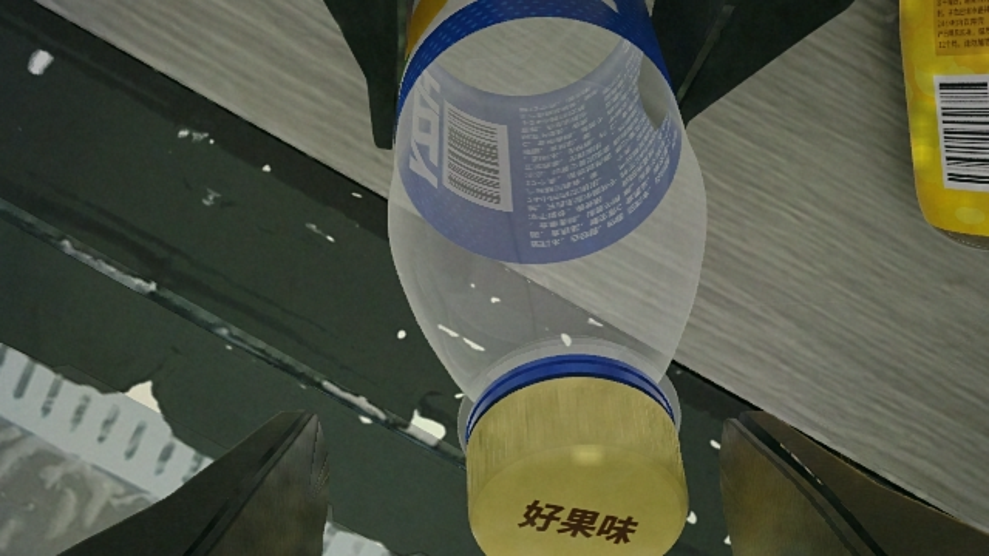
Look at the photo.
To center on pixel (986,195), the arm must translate right.
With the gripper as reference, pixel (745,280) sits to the right.
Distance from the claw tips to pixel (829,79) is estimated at 9 in.
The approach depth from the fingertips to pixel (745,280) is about 6 in.
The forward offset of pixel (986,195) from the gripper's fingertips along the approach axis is 5 in.
